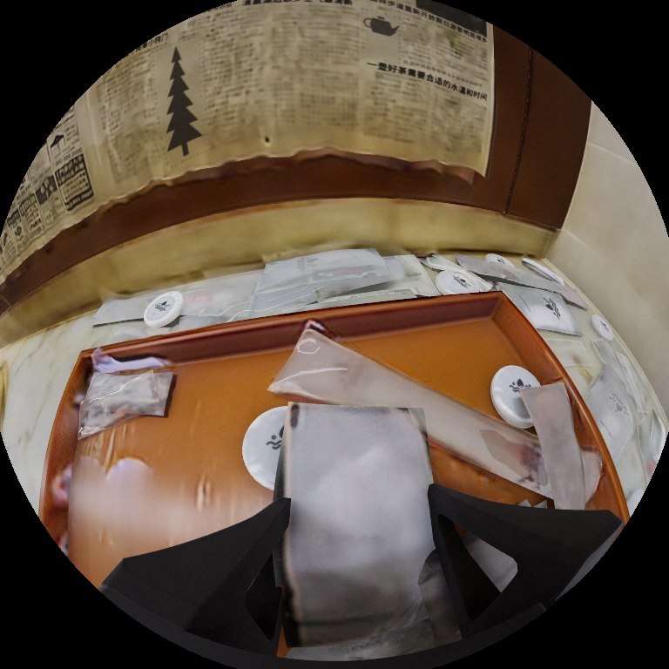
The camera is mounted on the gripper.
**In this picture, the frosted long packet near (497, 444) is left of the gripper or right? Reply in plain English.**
Right, as far as I can tell.

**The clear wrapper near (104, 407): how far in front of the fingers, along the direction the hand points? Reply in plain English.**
That'd be 0.018 metres.

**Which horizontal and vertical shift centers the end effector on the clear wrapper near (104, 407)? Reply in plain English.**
Approximately 0.164 metres to the left and 0.022 metres up.

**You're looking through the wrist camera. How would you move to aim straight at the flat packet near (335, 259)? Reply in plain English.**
Correction is 0.011 metres to the left and 0.131 metres up.

